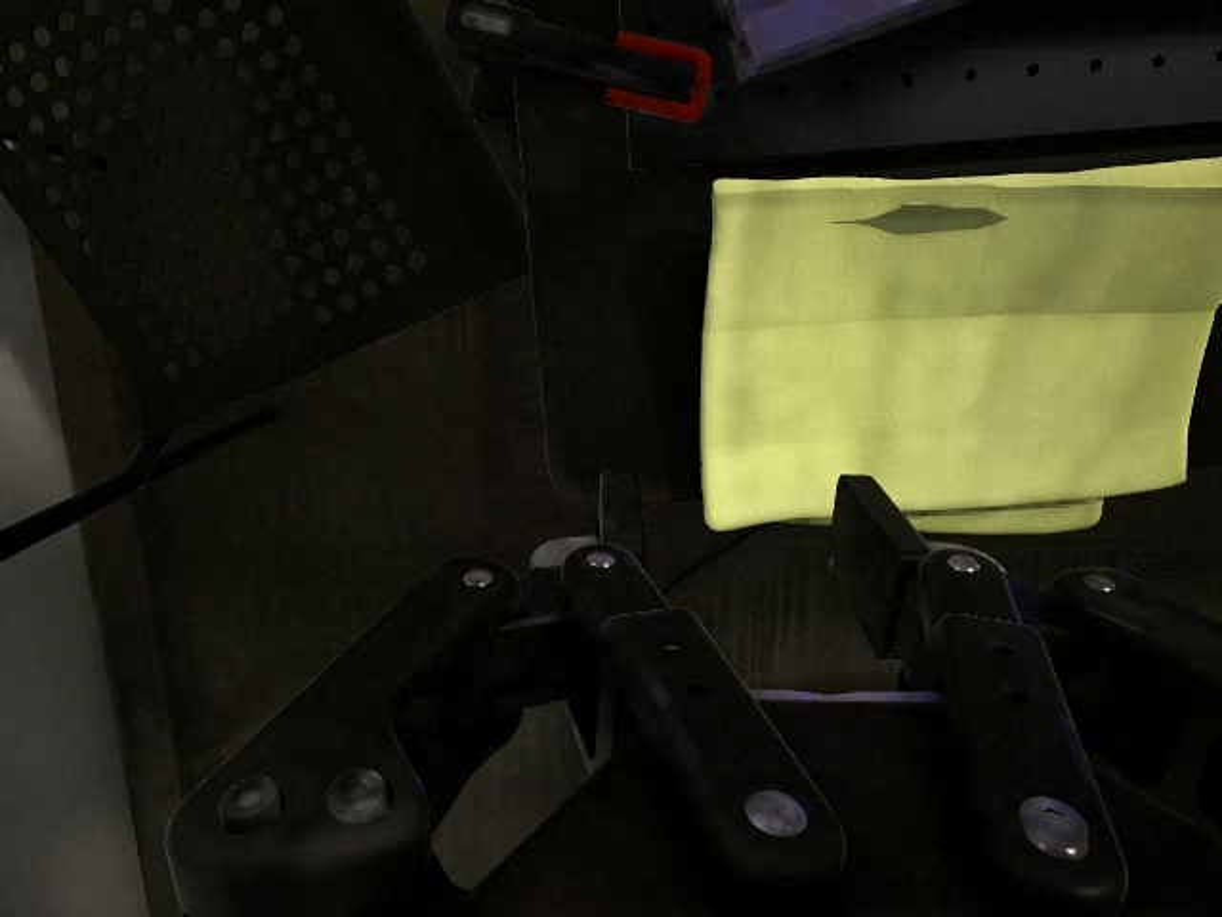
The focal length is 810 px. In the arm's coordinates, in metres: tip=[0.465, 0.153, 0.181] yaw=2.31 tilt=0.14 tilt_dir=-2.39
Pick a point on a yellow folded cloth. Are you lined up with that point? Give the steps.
Yellow folded cloth: at (980, 314)
Spot straight below the gripper: (663, 380)
Gap right in the picture ≈ 0.127 m
Gap up in the picture ≈ 0.035 m
Picture right, in the arm's axes = (cos(yaw), sin(yaw)) = (cos(2.31), sin(2.31)) = (-0.674, 0.739)
Picture up, in the arm's axes = (-sin(yaw), cos(yaw)) = (-0.739, -0.674)
Move = gap right × picture right + gap up × picture up = 0.127 × (-0.674, 0.739) + 0.035 × (-0.739, -0.674) = (-0.111, 0.070) m
New position = tip + move = (0.465, 0.153) + (-0.111, 0.070) = (0.354, 0.223) m
Length of the move = √((-0.111)² + 0.070²) = 0.131 m
Lined up (within 0.02 m)? 0.131 ≥ 0.02, so no
